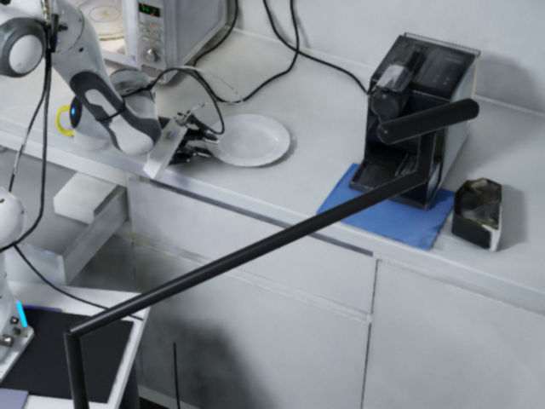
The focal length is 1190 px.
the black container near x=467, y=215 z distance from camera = 243 centimetres.
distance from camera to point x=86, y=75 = 218 centimetres.
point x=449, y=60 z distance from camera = 251 centimetres.
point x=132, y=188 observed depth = 267 centimetres.
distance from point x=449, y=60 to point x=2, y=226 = 100 centimetres.
